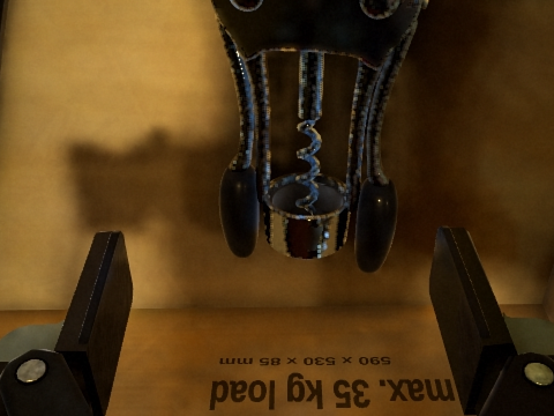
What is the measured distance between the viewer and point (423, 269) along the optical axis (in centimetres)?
24.9

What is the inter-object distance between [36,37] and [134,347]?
0.393ft

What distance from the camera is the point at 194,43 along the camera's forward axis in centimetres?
19.4

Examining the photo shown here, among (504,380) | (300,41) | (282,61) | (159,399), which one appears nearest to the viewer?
(504,380)

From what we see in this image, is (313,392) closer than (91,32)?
No

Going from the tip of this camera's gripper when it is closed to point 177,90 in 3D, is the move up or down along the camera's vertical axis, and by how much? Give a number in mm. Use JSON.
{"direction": "up", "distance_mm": 45}

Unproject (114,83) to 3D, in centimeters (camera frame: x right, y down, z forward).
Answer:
(-5.2, -3.9, 20.3)

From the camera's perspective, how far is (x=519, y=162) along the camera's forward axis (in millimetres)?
219

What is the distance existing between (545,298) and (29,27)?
8.35 inches

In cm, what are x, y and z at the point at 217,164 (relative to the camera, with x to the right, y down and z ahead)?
(-2.1, -1.5, 22.1)

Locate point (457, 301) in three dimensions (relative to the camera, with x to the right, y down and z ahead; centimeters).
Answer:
(3.8, 2.0, 13.5)

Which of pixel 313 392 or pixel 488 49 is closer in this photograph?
pixel 488 49

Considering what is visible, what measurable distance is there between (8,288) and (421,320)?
167mm

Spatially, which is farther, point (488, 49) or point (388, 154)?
point (388, 154)

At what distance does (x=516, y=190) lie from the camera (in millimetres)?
225

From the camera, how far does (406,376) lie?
232 millimetres

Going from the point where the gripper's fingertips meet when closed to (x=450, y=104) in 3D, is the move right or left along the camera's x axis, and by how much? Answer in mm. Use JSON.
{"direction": "right", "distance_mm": 55}

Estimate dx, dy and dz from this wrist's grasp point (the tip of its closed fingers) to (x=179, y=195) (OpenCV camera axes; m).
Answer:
(-0.036, -0.012, 0.067)

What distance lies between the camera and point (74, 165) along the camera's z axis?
222 millimetres

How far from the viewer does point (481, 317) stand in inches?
4.87

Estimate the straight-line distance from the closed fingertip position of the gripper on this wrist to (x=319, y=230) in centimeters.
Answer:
4.0

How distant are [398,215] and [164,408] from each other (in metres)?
0.108

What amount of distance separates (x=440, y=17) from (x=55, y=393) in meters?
0.147

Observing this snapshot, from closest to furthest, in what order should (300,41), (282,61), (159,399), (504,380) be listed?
(504,380)
(300,41)
(282,61)
(159,399)

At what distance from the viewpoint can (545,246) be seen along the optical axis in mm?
241

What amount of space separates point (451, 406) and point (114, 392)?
0.120 metres

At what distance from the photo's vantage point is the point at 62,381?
109 mm
